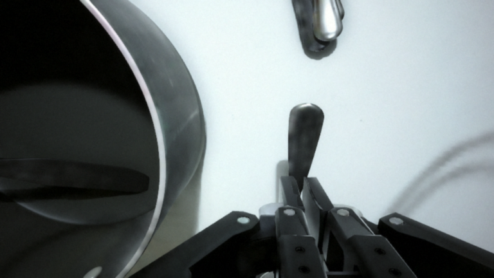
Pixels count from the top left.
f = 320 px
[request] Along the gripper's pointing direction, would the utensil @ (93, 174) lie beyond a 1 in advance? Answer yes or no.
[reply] Yes.
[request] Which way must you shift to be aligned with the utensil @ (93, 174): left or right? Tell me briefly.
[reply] The utensil @ (93, 174) lies to the gripper's left.
